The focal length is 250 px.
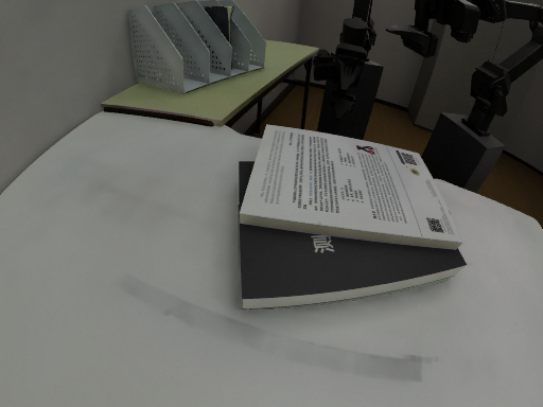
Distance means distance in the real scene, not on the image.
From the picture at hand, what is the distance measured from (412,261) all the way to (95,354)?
0.330 metres

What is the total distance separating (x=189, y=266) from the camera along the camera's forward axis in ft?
0.803

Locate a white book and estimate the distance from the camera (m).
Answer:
(336, 192), 0.260 m

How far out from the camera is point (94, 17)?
1.226 feet

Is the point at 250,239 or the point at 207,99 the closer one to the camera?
the point at 250,239

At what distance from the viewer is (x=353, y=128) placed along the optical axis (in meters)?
0.877

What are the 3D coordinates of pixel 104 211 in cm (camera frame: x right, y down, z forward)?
(-23.2, 1.1, 28.6)

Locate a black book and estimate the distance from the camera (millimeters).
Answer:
[326, 277], 203 millimeters

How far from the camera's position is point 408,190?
0.909ft

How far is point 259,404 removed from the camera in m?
0.155

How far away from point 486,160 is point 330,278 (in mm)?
485

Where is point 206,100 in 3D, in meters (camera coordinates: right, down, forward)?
(-0.149, -0.236, 0.513)

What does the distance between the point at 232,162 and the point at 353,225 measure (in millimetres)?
219

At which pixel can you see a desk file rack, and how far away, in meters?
[180,33], 0.527 meters

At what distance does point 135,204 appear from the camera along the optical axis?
30.0 cm

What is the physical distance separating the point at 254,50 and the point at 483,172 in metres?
0.766

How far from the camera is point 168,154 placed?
0.383m

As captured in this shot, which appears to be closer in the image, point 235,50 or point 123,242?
point 123,242

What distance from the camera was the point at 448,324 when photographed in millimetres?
203
